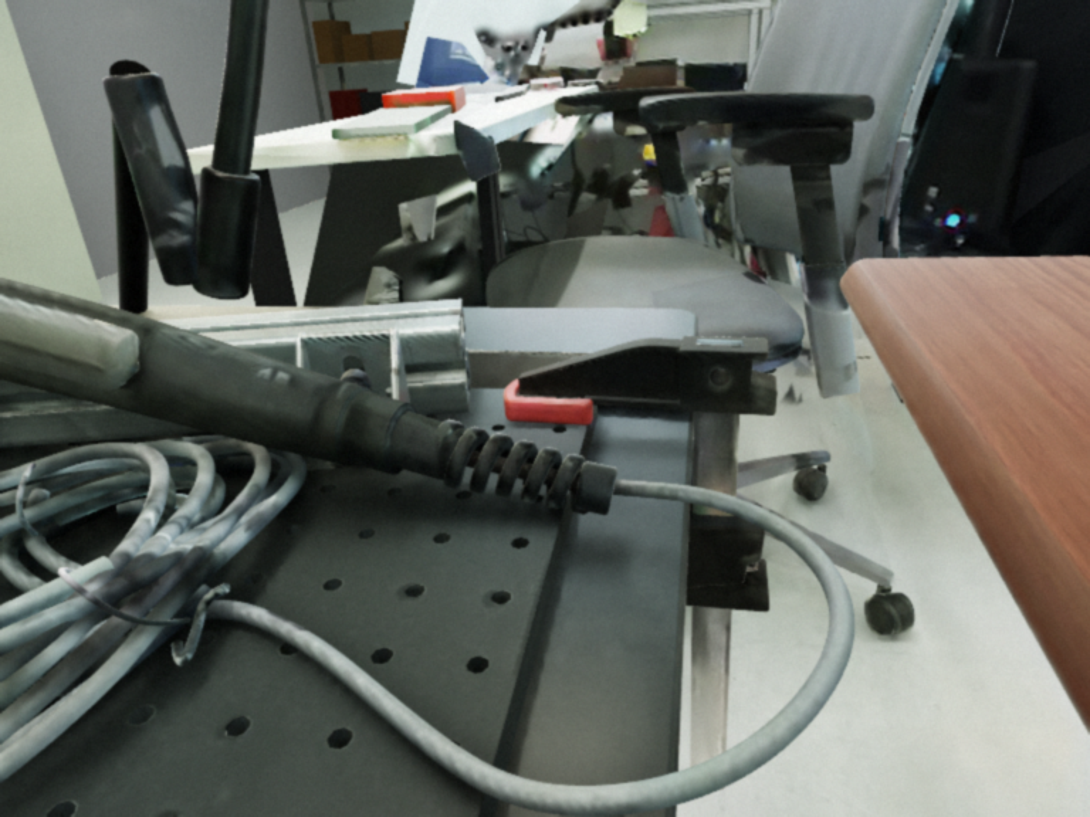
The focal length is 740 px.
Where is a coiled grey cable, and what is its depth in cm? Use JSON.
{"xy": [33, 621], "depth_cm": 15.2}
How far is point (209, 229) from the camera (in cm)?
36.6
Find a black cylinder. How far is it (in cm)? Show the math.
Pixel: (135, 363)
Endpoints: (290, 452), (311, 370)
Size in pixels = √((311 - 290)² + (452 - 370)²) = 85 px
Real size ≈ 2.7 cm
Distance = focal length × real size / size in pixels = 740 × 2.7 / 85 = 23.5 cm
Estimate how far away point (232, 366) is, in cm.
23.0
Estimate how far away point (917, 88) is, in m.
0.92
